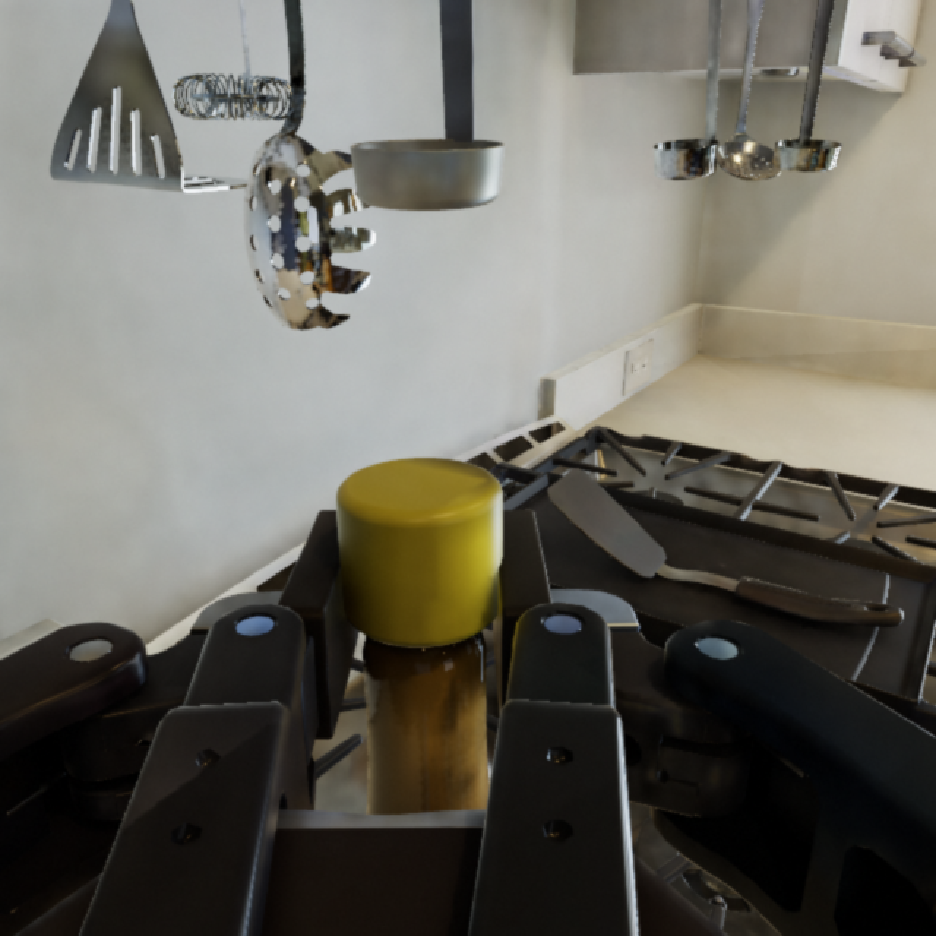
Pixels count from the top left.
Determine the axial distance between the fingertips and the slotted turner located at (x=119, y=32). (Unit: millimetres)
About 278 millimeters, forward only.
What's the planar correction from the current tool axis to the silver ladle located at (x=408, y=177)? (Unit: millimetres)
The alignment correction needed for the silver ladle located at (x=408, y=177) in the gripper's frame is 13 millimeters to the left and 66 millimeters up.
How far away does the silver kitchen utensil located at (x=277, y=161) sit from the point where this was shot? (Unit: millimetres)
The camera is 341 millimeters from the silver kitchen utensil located at (x=277, y=161).
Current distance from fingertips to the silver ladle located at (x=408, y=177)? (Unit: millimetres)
Close to 174 millimeters.
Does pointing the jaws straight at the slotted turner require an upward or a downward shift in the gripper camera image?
Up from the camera's view.
